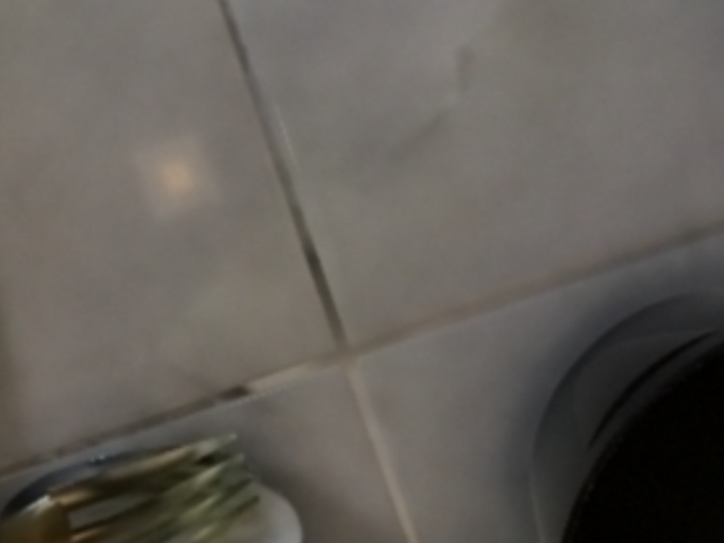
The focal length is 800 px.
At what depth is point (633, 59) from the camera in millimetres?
184

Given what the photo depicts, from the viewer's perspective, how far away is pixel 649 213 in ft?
0.638

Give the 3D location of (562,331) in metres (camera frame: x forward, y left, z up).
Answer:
(0.199, -0.046, -0.014)

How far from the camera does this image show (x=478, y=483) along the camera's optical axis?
0.681 feet

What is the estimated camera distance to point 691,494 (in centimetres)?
20.8

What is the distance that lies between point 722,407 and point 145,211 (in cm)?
14.3

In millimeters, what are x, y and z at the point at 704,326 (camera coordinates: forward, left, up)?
(162, -63, -10)

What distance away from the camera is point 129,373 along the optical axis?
0.600 ft

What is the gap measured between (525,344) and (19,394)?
121 millimetres

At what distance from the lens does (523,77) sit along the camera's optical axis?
0.180 metres

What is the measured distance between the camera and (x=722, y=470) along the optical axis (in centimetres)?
20.8

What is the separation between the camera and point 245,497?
178 mm

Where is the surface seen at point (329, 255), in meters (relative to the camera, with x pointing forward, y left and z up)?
(0.184, 0.008, 0.004)

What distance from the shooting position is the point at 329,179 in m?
0.179
